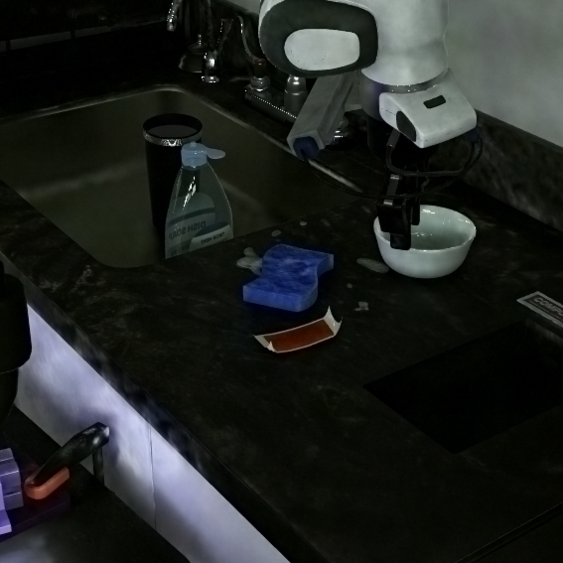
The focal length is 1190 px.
Measured from the camera, the blue sponge seen at <283, 285> is 1.32 meters away.
Measured from the camera, the sachet seen at <285, 343> is 1.24 meters away.
Measured from the camera, the clear soap bottle seen at <202, 197> is 1.48 meters away.
Measured from the camera, the spot at pixel <189, 387> is 1.18 meters away.
Measured from the camera, the spot at pixel <261, 240> is 1.46 meters away.
Measured from the camera, the spot at pixel <402, 340> is 1.26 meters away.
